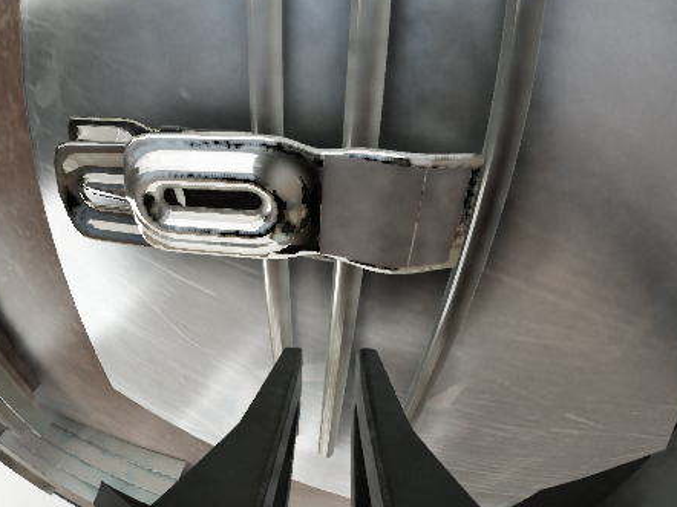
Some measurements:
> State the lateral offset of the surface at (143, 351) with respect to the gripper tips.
left 98 millimetres
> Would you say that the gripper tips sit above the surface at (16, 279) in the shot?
no
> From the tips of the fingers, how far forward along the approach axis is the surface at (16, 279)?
around 94 millimetres
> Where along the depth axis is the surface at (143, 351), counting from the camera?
around 168 millimetres
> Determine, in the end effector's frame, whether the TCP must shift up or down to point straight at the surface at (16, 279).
down
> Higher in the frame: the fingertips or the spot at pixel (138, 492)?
the fingertips
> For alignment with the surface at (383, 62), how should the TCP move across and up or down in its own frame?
right 9 millimetres, up 78 millimetres
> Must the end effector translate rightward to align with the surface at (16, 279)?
no
